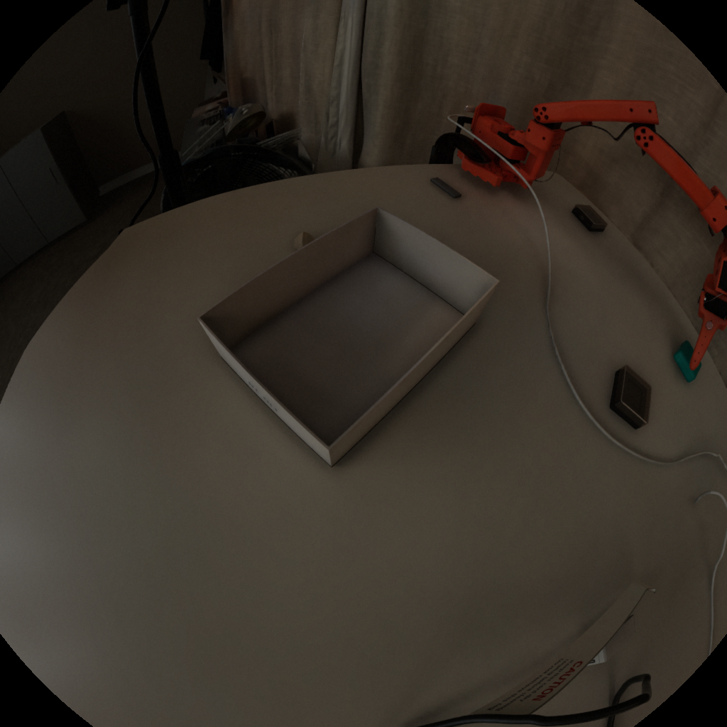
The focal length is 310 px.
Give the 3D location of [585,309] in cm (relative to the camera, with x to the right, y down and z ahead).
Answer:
(23.0, -5.6, 26.3)

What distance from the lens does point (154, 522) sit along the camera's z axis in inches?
6.15

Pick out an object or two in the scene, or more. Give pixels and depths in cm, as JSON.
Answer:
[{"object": "open rectangular bin", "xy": [351, 287], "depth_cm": 24.8}, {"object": "small black case", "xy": [634, 404], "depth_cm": 19.7}]

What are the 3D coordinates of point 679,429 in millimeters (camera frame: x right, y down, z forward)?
(335, 70, 204)

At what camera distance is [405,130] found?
30.58 inches

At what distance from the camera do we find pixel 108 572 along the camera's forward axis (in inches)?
5.18

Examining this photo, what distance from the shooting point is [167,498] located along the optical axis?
16.5cm

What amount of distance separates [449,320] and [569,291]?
6.18 inches

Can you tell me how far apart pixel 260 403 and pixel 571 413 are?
23.6cm

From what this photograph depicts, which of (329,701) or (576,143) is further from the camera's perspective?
(576,143)

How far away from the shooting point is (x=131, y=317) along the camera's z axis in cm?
22.8

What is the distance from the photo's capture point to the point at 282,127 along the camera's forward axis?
0.933m

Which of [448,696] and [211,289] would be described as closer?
[448,696]

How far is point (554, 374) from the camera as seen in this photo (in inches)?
8.85

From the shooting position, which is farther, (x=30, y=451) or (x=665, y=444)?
(x=665, y=444)

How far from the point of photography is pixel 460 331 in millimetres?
204

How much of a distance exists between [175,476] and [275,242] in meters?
0.220

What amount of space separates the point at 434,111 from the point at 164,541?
110.8cm
